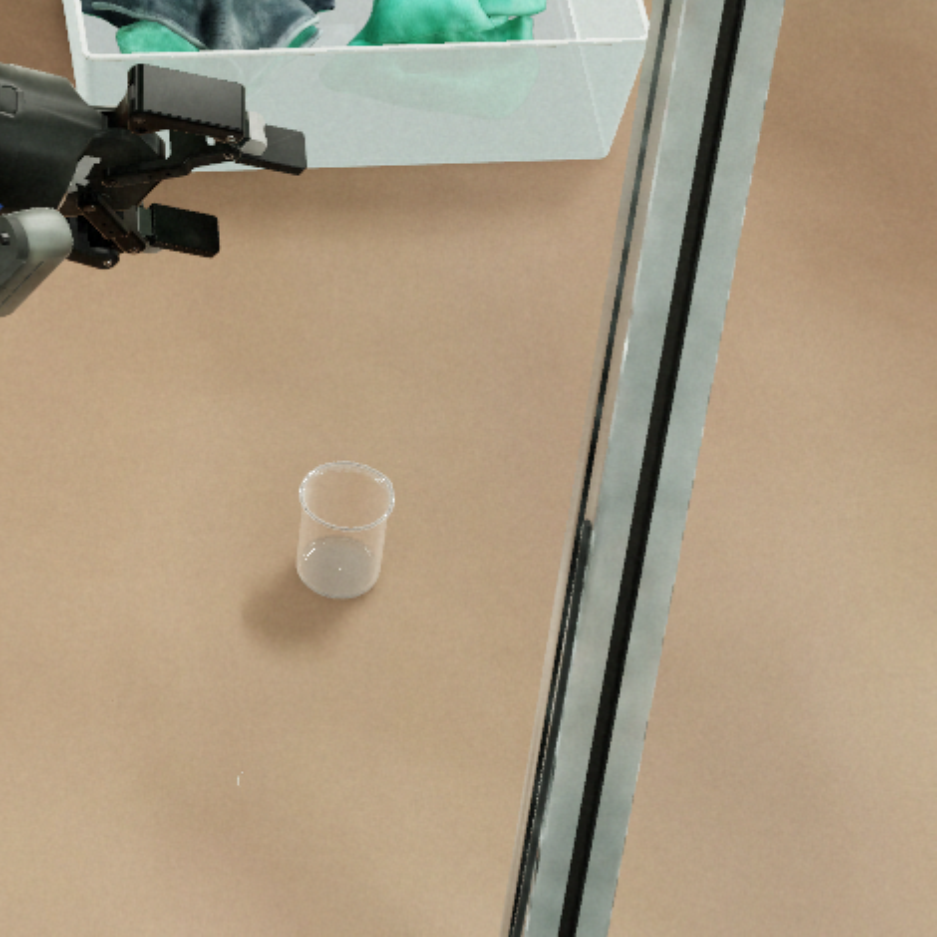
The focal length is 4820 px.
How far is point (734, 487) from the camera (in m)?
2.609
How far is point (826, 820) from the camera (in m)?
2.449
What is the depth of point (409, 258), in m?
2.714
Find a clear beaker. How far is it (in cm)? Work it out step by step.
Pixel: (347, 549)
Endpoints: (343, 597), (348, 460)
Size in the image = √((348 - 343)² + (597 - 460)²) = 137 px
True size ≈ 7.2 cm
Depth = focal length · true size / size in the image = 4820 · 7.2 / 137 = 253.3 cm
